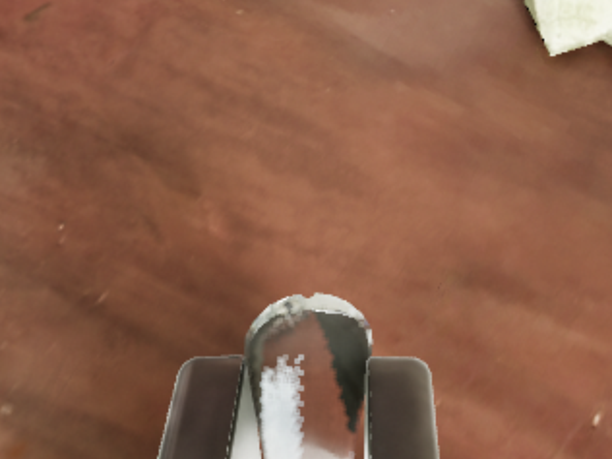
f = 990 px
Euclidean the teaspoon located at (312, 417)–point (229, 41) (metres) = 0.40
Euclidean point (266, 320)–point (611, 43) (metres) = 0.41
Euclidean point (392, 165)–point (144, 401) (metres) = 0.15
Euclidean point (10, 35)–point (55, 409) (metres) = 0.19
